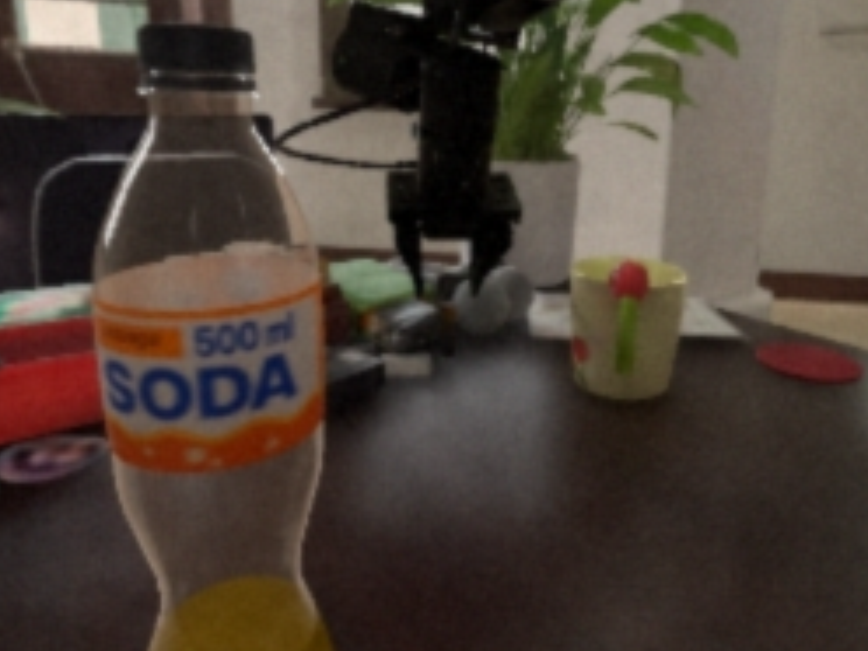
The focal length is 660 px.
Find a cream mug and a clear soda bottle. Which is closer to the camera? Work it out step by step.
Cream mug: at (628, 348), depth ≈ 45.1 cm
Clear soda bottle: at (183, 306), depth ≈ 16.4 cm
Depths: 16.4 < 45.1
Answer: clear soda bottle
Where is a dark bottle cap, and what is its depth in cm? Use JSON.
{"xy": [232, 54], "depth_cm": 17.2}
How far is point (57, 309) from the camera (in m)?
0.526
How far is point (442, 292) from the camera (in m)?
0.636
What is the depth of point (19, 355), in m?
0.489
